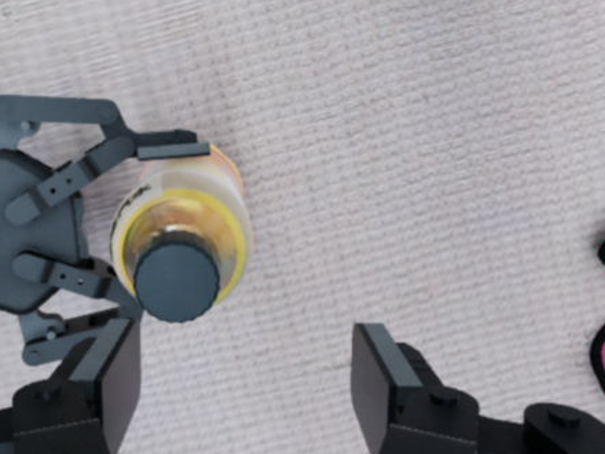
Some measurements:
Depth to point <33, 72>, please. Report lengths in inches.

15.0 inches

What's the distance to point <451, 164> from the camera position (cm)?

42.1 centimetres

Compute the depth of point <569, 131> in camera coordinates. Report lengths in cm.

42.4 centimetres

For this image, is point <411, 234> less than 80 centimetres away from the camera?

Yep

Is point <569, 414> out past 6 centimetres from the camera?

Yep

